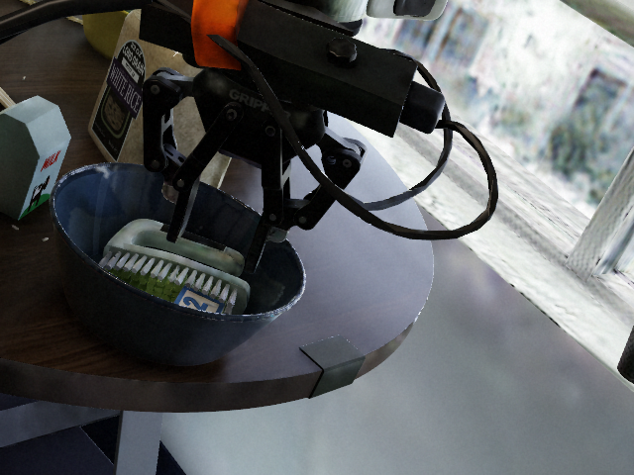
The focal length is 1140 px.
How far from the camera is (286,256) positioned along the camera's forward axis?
2.601ft

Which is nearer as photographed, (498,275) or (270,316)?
(270,316)

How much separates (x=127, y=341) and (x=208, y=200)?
154 mm

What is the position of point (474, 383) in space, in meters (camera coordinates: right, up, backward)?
(0.220, -0.205, -1.594)

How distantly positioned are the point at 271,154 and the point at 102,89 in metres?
0.318

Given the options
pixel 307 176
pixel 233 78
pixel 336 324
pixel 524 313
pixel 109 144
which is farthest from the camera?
pixel 524 313

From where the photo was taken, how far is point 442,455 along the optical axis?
164.0 cm

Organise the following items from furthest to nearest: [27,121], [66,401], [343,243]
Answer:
[343,243] > [27,121] > [66,401]

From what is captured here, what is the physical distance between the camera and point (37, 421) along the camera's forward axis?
4.193 ft

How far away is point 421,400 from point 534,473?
0.695 ft

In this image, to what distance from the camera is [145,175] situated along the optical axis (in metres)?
0.810

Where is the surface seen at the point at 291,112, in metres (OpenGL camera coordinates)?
(-0.015, 0.073, -0.666)

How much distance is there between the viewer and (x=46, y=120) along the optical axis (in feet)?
2.631

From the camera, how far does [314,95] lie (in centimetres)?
57.0

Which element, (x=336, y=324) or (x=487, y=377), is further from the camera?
(x=487, y=377)

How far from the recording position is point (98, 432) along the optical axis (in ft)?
7.445

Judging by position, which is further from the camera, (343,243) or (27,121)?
(343,243)

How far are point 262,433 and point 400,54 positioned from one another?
1353 mm

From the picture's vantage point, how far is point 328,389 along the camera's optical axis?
2.707 ft

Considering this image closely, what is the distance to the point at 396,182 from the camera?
1160 millimetres

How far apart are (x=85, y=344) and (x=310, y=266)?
10.16 inches

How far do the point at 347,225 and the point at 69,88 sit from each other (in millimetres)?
281

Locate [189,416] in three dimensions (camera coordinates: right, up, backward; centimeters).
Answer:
(-23.1, -32.5, -206.6)
